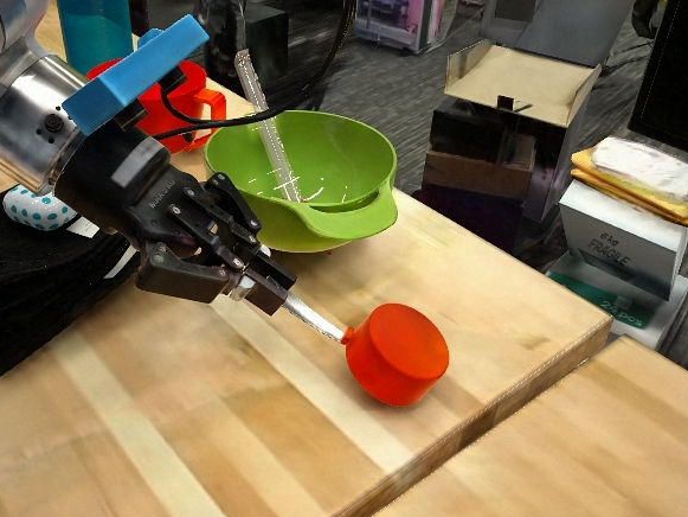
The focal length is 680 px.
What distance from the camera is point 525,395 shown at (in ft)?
1.86

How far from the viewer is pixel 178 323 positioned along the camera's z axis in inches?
22.88

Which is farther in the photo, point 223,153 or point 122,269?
point 223,153

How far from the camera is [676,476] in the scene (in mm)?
486

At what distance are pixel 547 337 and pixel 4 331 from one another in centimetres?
44.7

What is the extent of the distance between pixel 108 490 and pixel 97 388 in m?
0.10

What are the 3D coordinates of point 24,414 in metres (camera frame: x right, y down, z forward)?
(-0.232, 0.113, 0.490)

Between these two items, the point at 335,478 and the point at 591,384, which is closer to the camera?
the point at 335,478

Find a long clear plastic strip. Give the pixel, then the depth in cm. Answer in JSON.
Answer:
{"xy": [291, 189], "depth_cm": 69.1}

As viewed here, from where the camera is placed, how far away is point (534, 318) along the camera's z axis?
2.036ft

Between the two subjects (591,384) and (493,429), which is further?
(591,384)

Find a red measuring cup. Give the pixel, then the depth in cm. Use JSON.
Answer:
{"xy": [386, 361], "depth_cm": 48.6}

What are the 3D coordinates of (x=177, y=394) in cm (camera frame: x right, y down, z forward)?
(-12.7, 10.3, 51.6)

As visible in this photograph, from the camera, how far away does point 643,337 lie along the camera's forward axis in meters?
1.73

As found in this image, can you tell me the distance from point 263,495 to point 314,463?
43 millimetres

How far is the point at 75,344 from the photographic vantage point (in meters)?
0.55

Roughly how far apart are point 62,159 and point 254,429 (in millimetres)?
230

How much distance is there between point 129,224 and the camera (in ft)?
1.52

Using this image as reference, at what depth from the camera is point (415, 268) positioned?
670 mm
